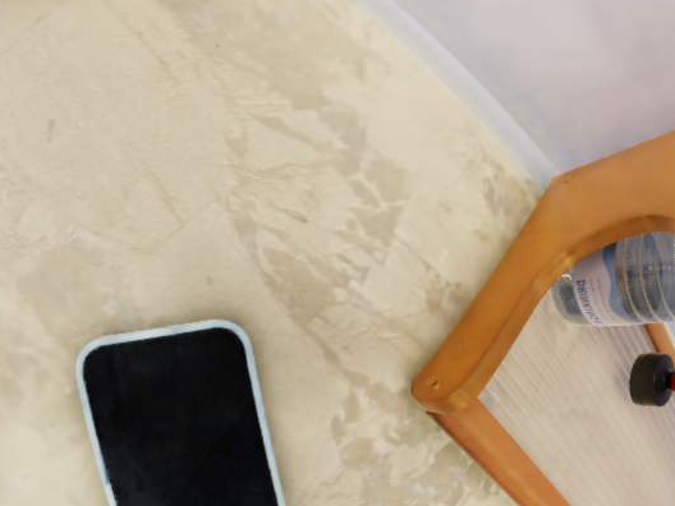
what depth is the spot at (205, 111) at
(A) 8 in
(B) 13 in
(A) 8 in
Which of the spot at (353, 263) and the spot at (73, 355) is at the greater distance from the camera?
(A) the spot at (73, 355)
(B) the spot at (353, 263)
(B) the spot at (353, 263)
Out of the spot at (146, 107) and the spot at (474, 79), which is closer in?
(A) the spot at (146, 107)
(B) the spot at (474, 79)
(A) the spot at (146, 107)
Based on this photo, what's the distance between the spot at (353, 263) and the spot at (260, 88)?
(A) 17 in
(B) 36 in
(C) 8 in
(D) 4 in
(D) 4 in
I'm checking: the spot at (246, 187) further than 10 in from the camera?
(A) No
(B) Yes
(A) No
